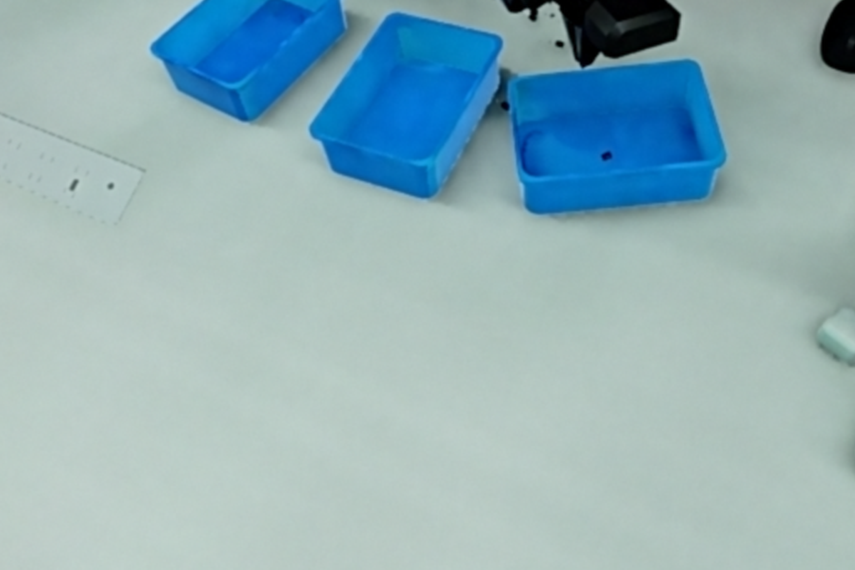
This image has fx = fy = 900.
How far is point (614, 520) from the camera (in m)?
0.61
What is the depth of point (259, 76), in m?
0.85
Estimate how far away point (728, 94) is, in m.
0.84
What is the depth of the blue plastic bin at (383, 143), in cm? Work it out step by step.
Physical size ≈ 17.7 cm
Edges: (361, 180), (450, 23)
Size in pixels = √((450 − 361)² + (180 − 23)²) = 180 px
Distance from the camera = focal length × physical size ÷ size in pixels = 900 × 17.7 ÷ 180 = 88.5 cm
